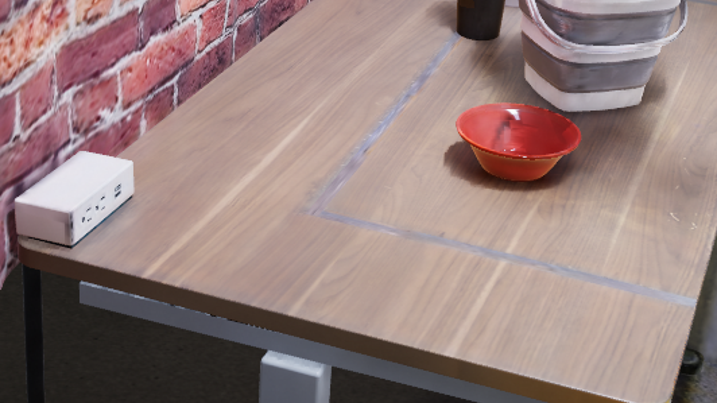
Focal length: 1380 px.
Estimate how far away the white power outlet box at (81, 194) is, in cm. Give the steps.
True size ≈ 15.1 cm
Opposite edges: (27, 235), (129, 160)
Size in pixels = √((129 − 27)² + (235 − 160)²) = 127 px
Distance = focal length × true size / size in pixels = 1380 × 15.1 / 127 = 164.1 cm
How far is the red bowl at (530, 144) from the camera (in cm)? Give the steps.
True size ≈ 14.4 cm
Opposite edges: (462, 138), (576, 147)
Size in pixels = √((576 − 462)² + (147 − 138)²) = 114 px
Distance = focal length × true size / size in pixels = 1380 × 14.4 / 114 = 174.3 cm
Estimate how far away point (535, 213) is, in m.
1.69
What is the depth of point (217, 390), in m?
2.74
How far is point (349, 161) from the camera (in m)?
1.77
